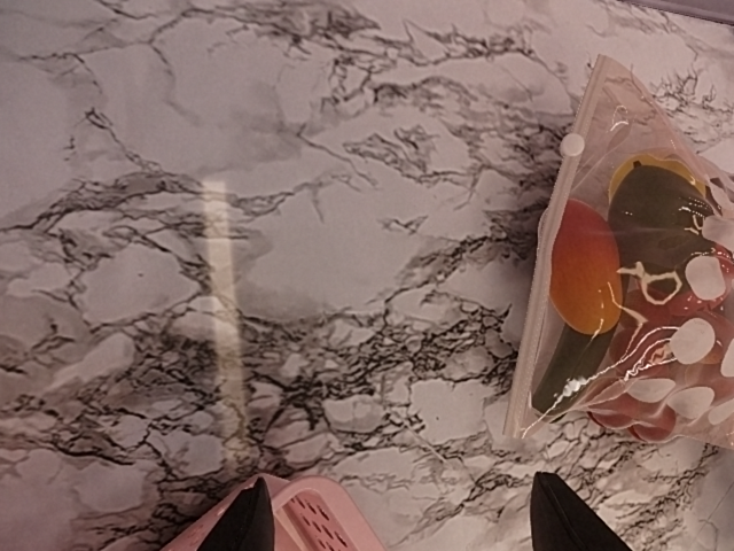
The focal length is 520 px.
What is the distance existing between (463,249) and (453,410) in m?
0.111

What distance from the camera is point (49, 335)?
0.264m

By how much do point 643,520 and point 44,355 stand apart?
418 mm

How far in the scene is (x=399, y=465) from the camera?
325 millimetres

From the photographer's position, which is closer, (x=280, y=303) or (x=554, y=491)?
(x=554, y=491)

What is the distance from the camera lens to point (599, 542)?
73 mm

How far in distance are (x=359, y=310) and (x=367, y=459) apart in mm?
91

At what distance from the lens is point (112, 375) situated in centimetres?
27.2

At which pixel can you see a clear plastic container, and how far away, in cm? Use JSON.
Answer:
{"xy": [586, 327], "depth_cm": 31.1}

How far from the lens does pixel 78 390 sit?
0.868 feet

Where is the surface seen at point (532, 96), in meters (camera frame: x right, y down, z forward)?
(0.135, -0.145, 0.427)

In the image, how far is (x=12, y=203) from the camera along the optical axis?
267mm

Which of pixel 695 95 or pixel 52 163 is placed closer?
pixel 52 163

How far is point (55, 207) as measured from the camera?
275 mm

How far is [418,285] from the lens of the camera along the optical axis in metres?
0.353

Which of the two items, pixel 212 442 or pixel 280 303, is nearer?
pixel 212 442

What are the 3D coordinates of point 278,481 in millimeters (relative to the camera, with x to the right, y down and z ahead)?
(-42, 97, 247)

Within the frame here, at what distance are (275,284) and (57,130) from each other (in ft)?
0.468
